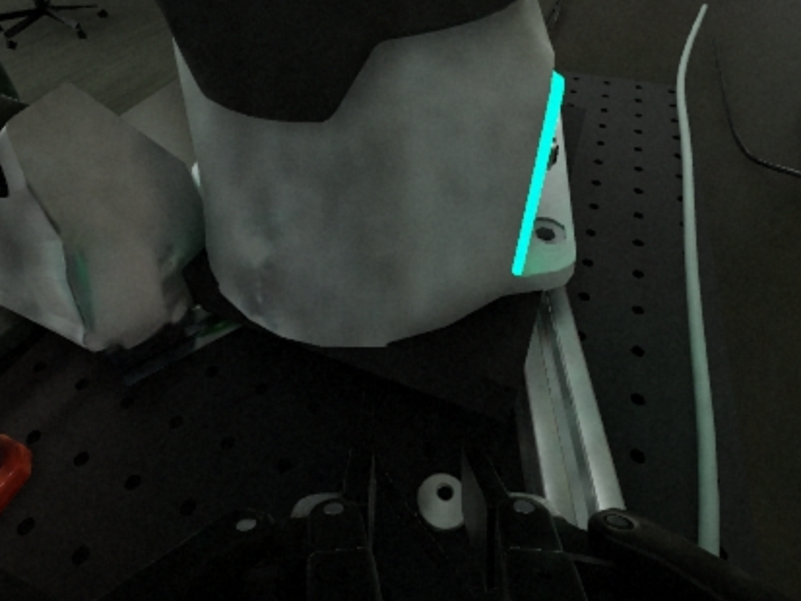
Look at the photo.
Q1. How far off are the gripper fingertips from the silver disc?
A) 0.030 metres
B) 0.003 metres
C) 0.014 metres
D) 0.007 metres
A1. A

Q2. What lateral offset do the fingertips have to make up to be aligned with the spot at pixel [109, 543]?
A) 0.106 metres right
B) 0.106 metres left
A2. B

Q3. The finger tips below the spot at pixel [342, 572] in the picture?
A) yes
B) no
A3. B

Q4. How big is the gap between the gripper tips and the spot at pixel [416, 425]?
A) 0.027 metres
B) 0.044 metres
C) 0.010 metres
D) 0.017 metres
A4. B

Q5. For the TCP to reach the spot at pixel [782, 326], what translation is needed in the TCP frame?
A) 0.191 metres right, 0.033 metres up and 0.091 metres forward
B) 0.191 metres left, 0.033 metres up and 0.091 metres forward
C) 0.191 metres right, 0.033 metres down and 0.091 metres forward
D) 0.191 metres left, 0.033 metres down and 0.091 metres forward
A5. A

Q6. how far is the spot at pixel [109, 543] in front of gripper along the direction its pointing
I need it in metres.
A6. 0.016 metres

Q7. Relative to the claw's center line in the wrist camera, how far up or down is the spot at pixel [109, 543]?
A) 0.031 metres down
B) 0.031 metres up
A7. A

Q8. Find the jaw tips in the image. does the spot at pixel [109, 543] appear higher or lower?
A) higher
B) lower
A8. B

